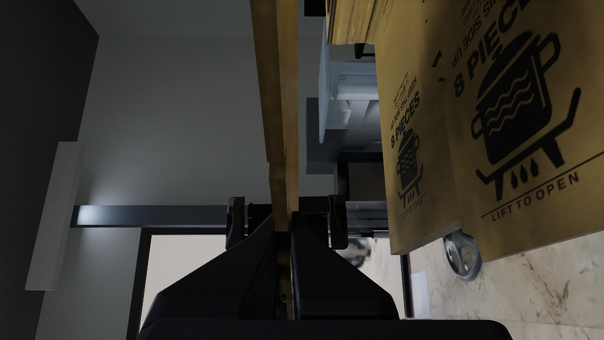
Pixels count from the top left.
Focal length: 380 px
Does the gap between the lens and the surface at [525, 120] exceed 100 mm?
yes

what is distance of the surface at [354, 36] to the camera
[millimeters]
720 mm

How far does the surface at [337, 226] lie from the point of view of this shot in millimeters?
423 mm

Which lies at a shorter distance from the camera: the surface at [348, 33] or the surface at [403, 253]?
the surface at [403, 253]

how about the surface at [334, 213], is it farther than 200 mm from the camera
yes

